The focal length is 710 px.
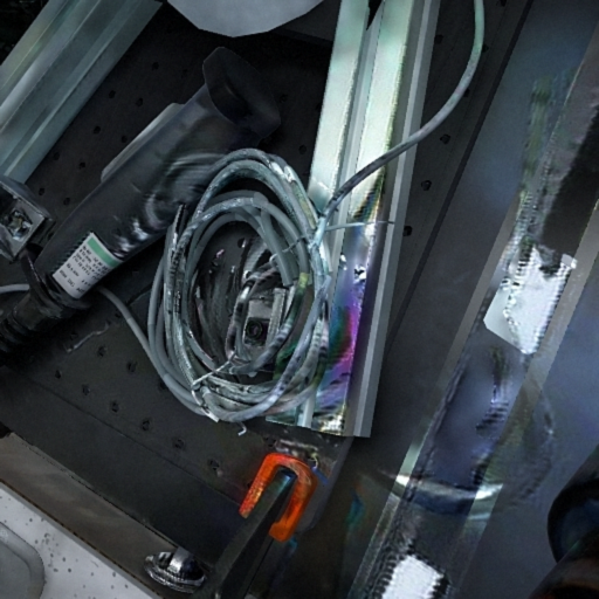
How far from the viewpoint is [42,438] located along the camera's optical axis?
1.471ft

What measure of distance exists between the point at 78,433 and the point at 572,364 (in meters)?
0.288

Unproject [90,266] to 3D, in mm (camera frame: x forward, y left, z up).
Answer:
(405, 119, 19)

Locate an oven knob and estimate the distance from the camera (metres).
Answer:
(173,569), 0.587 metres

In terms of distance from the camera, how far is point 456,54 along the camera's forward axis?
365 millimetres

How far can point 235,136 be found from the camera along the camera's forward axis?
372 millimetres

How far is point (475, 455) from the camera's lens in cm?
33.4

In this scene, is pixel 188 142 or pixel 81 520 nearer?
pixel 188 142

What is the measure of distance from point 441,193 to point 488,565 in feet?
0.581

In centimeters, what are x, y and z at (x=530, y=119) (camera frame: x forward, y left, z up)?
(35.4, -11.5, 8.9)

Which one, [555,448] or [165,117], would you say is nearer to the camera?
[555,448]

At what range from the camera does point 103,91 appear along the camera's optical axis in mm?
467

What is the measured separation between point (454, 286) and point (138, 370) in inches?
7.33

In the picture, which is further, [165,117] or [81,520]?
[81,520]

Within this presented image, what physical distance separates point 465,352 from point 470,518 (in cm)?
7.7

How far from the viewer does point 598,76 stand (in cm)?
34.4

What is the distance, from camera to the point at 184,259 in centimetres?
38.0

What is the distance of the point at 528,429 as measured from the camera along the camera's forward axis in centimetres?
32.7
